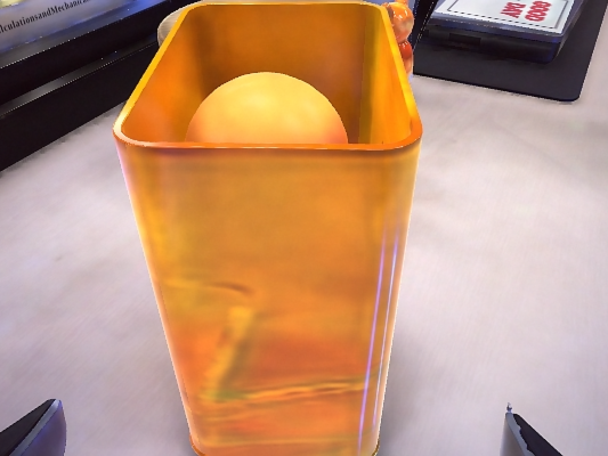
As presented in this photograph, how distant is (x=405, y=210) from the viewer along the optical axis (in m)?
0.108

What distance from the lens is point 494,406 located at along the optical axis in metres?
0.183

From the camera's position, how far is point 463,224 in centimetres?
26.0

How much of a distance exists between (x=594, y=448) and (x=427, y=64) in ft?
0.988

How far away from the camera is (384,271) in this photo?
0.379ft

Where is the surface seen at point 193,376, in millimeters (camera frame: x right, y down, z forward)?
(-29, 39, 141)

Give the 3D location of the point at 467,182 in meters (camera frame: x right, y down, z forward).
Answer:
(0.086, -0.024, 0.287)

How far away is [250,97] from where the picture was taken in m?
0.128

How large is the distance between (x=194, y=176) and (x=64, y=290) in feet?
0.507

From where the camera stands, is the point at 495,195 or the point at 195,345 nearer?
the point at 195,345

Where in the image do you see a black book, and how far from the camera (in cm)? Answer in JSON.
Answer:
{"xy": [122, 71], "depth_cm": 35.6}

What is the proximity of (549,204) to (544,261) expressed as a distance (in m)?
0.045

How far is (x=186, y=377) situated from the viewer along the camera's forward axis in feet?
0.467

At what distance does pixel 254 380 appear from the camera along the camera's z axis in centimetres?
14.0

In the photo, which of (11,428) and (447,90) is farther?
(447,90)

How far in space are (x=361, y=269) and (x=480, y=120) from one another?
25.9 centimetres

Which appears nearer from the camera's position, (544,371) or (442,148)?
(544,371)

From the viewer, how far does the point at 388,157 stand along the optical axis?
97 millimetres
